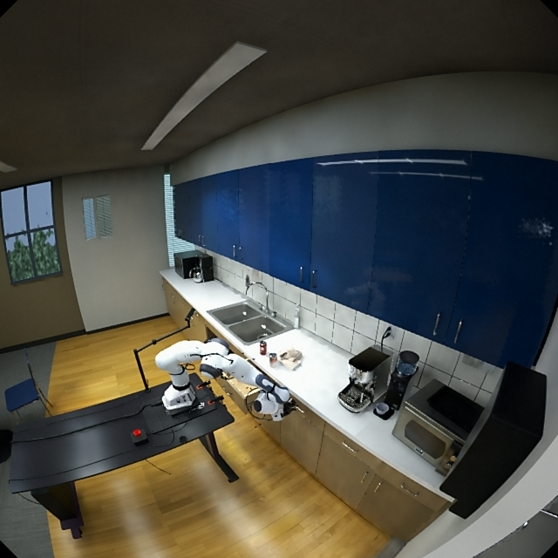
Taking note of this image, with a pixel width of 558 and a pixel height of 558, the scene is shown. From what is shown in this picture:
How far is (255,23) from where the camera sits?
56.0 centimetres

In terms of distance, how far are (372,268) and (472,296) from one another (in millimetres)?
516

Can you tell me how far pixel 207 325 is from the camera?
2698 mm

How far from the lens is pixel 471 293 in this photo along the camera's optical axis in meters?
0.862

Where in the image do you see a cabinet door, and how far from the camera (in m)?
(352, 484), 1.284 m

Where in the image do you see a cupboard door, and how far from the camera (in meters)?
(345, 217), 1.323 meters

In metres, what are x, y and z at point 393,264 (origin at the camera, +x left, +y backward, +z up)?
(-0.534, -1.148, 0.067)

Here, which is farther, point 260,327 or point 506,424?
point 260,327

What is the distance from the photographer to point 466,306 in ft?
2.901

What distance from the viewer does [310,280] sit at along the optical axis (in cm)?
163.3

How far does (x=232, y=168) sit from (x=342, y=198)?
4.236ft

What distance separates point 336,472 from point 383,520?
499 millimetres

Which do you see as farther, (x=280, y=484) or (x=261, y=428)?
(x=261, y=428)

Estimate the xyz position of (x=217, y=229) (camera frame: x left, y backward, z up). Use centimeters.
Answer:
(62.5, -259.9, 50.1)

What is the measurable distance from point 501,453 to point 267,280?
8.088ft

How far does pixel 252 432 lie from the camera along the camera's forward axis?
7.044 feet

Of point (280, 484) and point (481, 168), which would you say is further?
point (280, 484)

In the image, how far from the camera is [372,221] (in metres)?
1.196

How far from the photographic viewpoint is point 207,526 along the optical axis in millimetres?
1207
